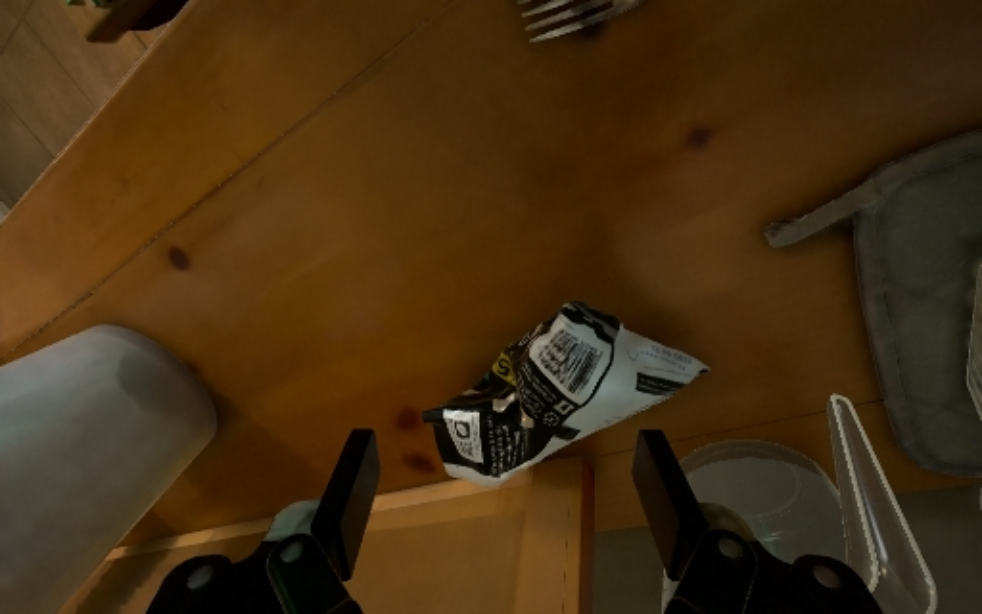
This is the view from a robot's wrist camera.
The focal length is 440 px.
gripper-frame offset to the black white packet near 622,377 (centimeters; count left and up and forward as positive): -6, -3, +6
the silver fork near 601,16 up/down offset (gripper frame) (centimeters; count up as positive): +14
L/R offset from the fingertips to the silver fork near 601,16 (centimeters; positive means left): -5
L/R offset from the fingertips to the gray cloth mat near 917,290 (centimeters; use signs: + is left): -21
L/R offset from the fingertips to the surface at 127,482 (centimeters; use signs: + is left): +29
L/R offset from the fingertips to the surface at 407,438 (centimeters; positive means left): +8
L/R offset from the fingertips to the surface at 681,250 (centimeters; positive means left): -10
